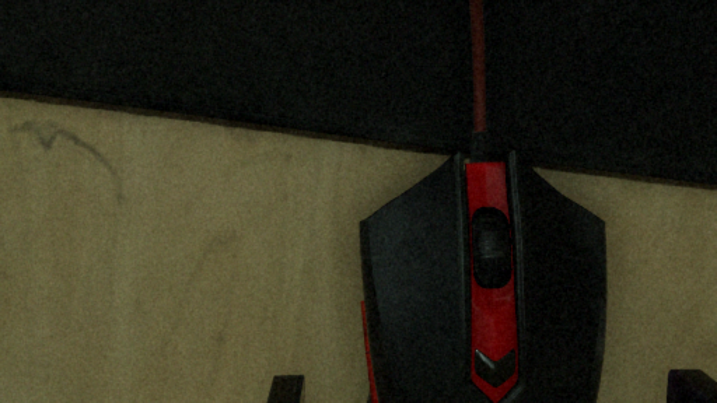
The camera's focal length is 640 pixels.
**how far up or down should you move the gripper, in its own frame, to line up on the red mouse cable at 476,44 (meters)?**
Move the gripper 0.088 meters up.

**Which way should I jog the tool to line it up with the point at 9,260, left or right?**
Left.

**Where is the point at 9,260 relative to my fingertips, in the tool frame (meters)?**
The gripper should go 0.137 meters left, 0.024 meters up and 0.034 meters forward.

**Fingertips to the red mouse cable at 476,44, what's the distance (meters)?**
The red mouse cable at 476,44 is 0.091 meters away.

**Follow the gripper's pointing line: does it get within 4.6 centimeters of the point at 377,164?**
no

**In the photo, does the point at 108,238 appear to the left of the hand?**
yes

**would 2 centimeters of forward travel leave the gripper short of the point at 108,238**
yes

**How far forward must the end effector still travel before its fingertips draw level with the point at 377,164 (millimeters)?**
Close to 33 millimeters.

